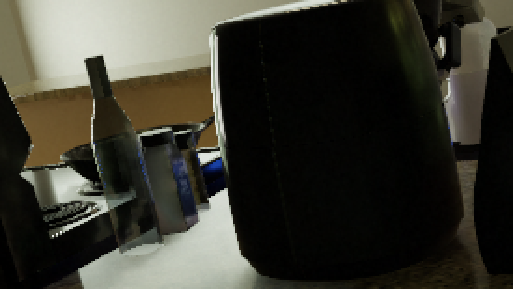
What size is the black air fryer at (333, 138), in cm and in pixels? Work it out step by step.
Physical size ≈ 32.2 cm
Opposite edges: (310, 0), (357, 279)
Size in the image = √((357 - 310)² + (279 - 0)²) = 283 px
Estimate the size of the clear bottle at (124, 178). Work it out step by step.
Physical size ≈ 23.8 cm
Opposite edges: (104, 97), (143, 255)
Size in the image = √((143 - 104)² + (255 - 97)²) = 163 px
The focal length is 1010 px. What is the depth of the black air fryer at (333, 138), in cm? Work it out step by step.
Depth = focal length · physical size / size in the image = 1010 · 32.2 / 283 = 114.9 cm
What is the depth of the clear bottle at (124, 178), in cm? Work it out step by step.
Depth = focal length · physical size / size in the image = 1010 · 23.8 / 163 = 147.5 cm
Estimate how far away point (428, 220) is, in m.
1.192
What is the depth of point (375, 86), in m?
1.132
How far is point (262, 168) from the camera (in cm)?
119.3
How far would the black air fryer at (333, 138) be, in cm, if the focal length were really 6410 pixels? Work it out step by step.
Depth = focal length · physical size / size in the image = 6410 · 32.2 / 283 = 729.3 cm
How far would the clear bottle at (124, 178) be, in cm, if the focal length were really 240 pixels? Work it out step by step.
Depth = focal length · physical size / size in the image = 240 · 23.8 / 163 = 35.0 cm
